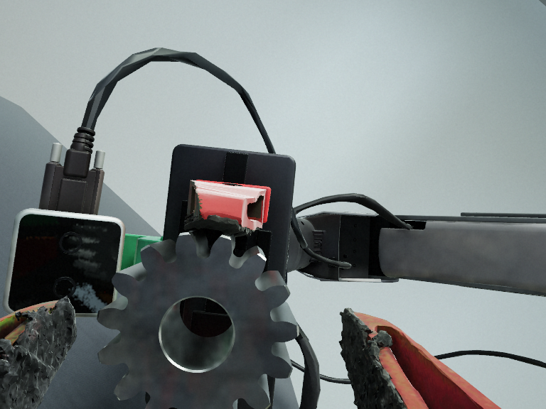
Input: Range to the spot at (317, 368)? Measure in meters. Just the number.
Output: 0.215
Input: Could you estimate how far the spot at (75, 269) is from the camera? Measure in meters. Just the number.
Output: 0.165
Input: Estimate the distance between the camera and the metal planetary gear near (210, 371). Measure in meters. Just the number.
Output: 0.087
Input: From where the camera sits, does the spot at (528, 274) lie nearer than the spot at (37, 237)? (Y/N)
Output: N
Input: What's the distance from my viewpoint to the spot at (24, 300)? Measure in meters. Just the number.
Output: 0.156
Input: which is deeper the spot at (115, 323) or the spot at (255, 196)
Output: spot at (255, 196)
Input: what's the real distance the metal planetary gear near (210, 371) to the spot at (528, 274)
Measure in meters. Just the number.
Output: 0.434
